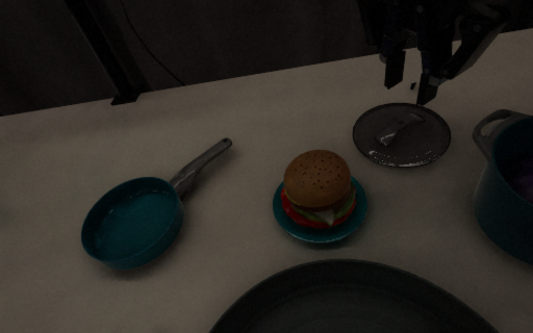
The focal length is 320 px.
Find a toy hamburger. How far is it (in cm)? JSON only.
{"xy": [319, 181], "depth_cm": 29.7}
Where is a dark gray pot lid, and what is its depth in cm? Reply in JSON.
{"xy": [388, 126], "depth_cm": 39.5}
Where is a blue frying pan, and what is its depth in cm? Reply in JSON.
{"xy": [113, 238], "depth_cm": 37.9}
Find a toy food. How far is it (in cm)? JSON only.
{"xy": [343, 209], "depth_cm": 31.5}
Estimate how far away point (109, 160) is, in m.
0.482
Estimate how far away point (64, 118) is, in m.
0.587
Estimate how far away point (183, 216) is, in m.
0.380
